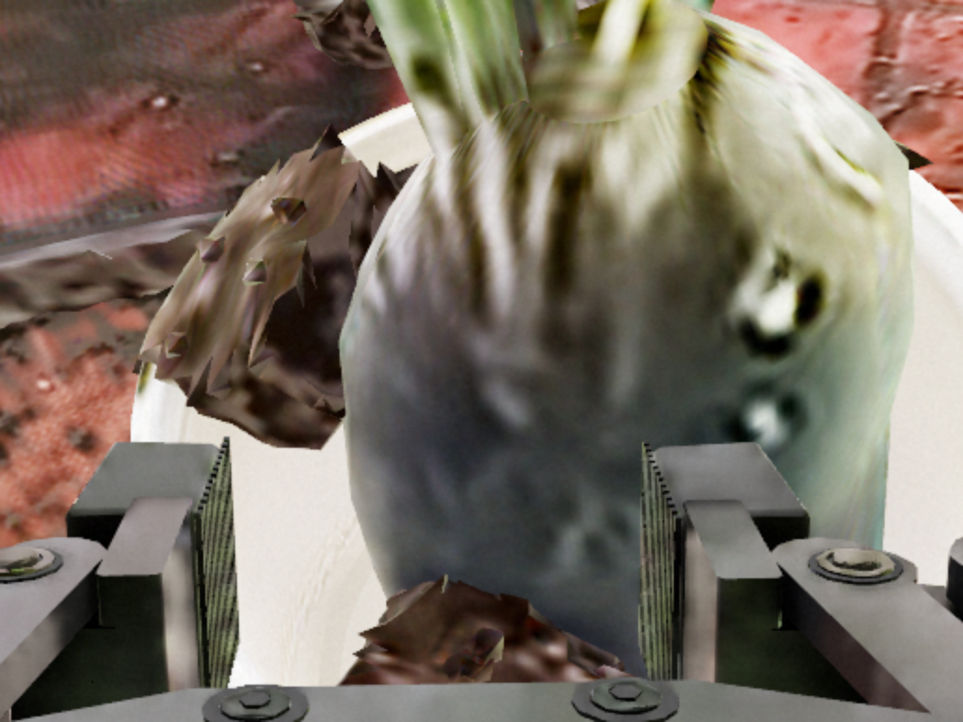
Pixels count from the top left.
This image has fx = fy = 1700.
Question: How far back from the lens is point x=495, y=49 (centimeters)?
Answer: About 15.0 centimetres

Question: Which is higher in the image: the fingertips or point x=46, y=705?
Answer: The fingertips

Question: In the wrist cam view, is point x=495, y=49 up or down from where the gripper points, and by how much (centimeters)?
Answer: 3.5 centimetres up

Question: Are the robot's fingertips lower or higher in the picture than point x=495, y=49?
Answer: Lower

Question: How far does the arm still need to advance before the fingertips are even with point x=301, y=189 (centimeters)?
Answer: About 7.0 centimetres

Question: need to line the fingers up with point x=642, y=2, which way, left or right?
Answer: Right

